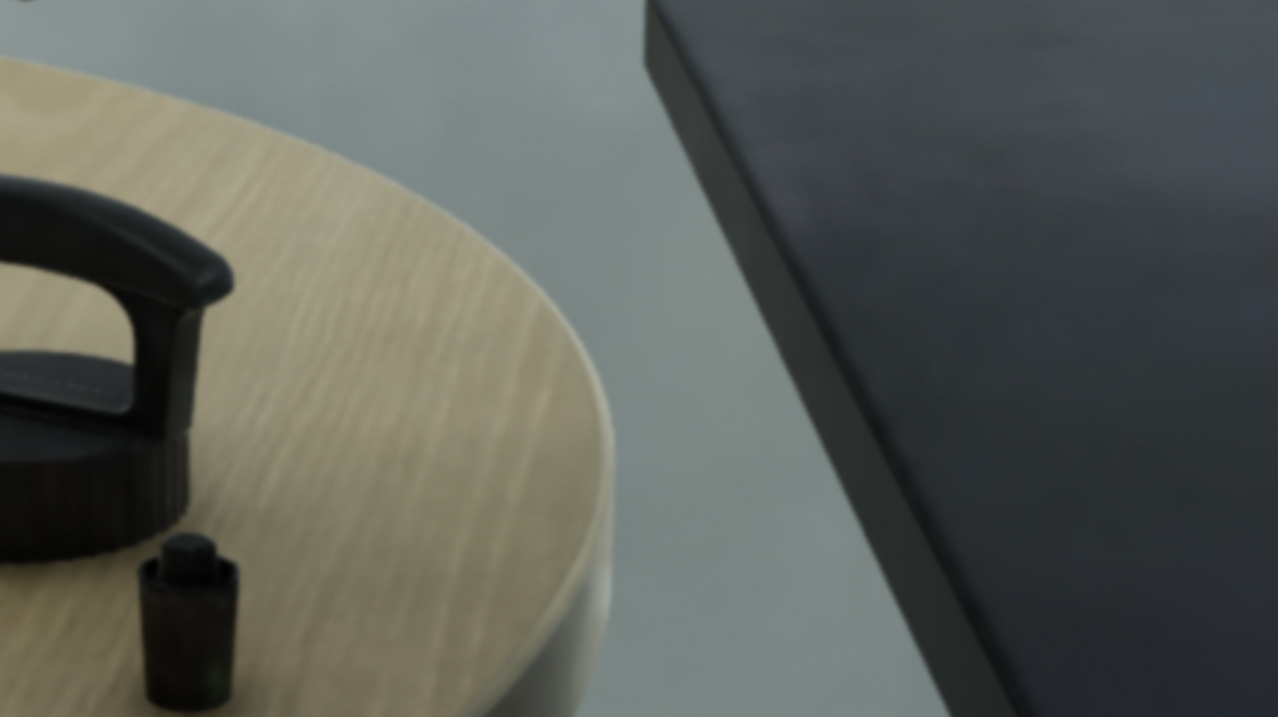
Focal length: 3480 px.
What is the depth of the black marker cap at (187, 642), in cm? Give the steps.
Actual size: about 3.0 cm
Opposite edges: (187, 533), (187, 710)
Size in pixels = 710 - 533 = 177 px
Distance from the camera = focal length * actual size / size in pixels = 3480 * 3.0 / 177 = 59.0 cm
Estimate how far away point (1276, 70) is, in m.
0.554
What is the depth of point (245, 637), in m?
0.635
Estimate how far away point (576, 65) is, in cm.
118.1
